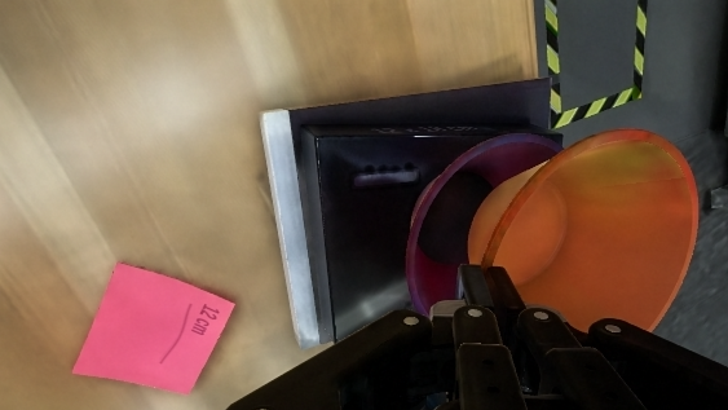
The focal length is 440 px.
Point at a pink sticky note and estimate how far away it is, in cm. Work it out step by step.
Location: (176, 314)
Edge pixels: (135, 382), (177, 279)
Apparent size = √((177 - 135)² + (382 - 279)²) = 111 px
Real size ≈ 7.1 cm
Depth = focal length × real size / apparent size = 440 × 7.1 / 111 = 28.1 cm
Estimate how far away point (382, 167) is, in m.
0.249
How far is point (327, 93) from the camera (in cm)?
26.8
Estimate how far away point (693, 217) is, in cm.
20.0
